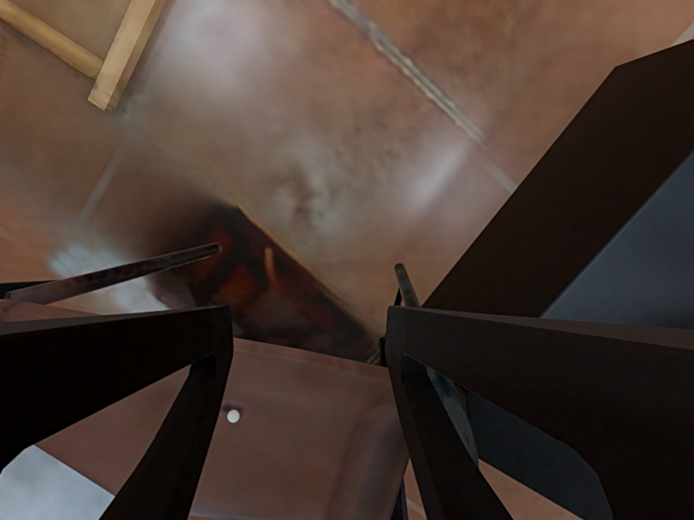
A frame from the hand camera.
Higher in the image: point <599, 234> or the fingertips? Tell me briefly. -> In the image, point <599, 234> appears higher than the fingertips.
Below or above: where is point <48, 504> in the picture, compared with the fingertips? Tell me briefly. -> Point <48, 504> appears below the fingertips in the picture.
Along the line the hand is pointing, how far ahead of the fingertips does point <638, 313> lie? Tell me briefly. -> Approximately 235mm.
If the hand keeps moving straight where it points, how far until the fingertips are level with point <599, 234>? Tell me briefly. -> Around 251mm to go.
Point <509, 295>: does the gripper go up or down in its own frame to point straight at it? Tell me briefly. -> Shift down.
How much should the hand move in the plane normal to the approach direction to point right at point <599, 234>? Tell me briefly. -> Move the gripper 302mm to the right and 22mm down.
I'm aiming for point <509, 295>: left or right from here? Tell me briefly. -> Right.
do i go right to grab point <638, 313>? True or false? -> true
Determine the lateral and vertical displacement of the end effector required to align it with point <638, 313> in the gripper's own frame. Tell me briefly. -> The gripper should go 349mm to the right and 106mm down.
